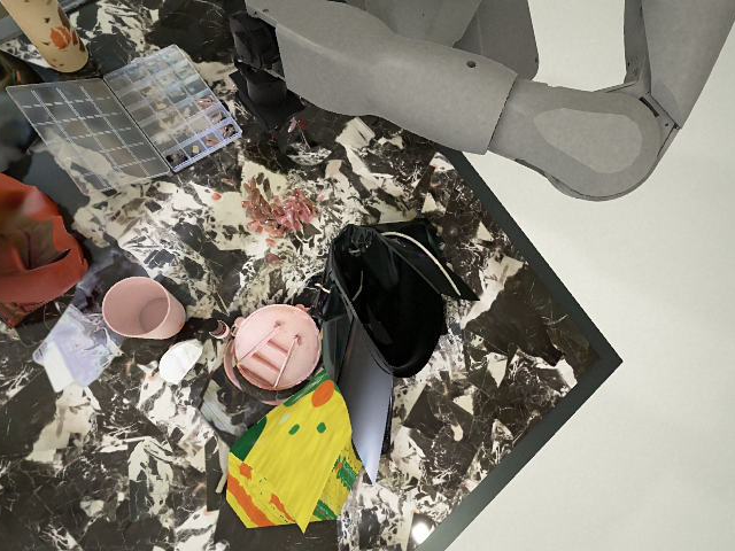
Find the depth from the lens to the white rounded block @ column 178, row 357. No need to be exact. around 67 cm
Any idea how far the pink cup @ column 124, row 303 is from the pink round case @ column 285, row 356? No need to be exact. around 25 cm
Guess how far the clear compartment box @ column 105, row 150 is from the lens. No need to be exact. around 69 cm
